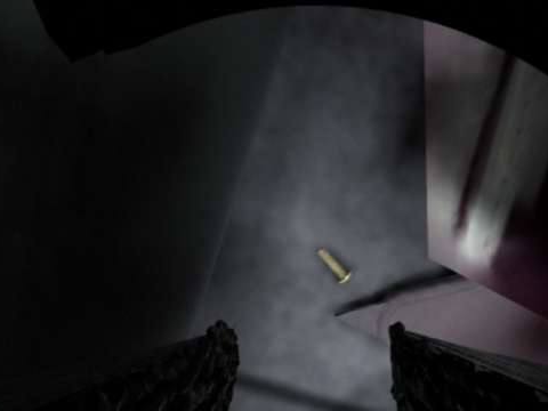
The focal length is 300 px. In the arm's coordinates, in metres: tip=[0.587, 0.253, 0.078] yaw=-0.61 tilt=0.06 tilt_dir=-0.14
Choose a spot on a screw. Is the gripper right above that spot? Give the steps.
Screw: pixel (322, 254)
Spot straight below the gripper: (304, 256)
Offset right in the image ≈ 0.013 m
Offset up in the image ≈ 0.003 m
Image right, in the arm's axes = (cos(yaw), sin(yaw)) = (cos(-0.61), sin(-0.61)) = (0.820, -0.573)
Image up, in the arm's axes = (-sin(yaw), cos(yaw)) = (0.573, 0.820)
Move = offset right × image right + offset up × image up = 0.013 × (0.820, -0.573) + 0.003 × (0.573, 0.820) = (0.012, -0.005) m
New position = tip + move = (0.587, 0.253) + (0.012, -0.005) = (0.599, 0.248) m
Length of the move = √(0.012² + (-0.005)²) = 0.013 m
Lined up (within 0.02 m)? 0.013 < 0.02, so yes
